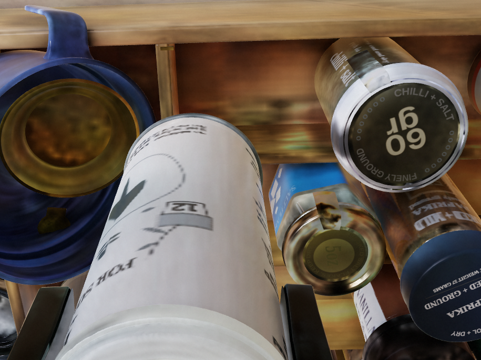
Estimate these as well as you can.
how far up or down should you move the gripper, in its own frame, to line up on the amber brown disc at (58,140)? down 0.9 inches
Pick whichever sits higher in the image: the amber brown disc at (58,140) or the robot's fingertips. the amber brown disc at (58,140)
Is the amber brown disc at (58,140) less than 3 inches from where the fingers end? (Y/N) N
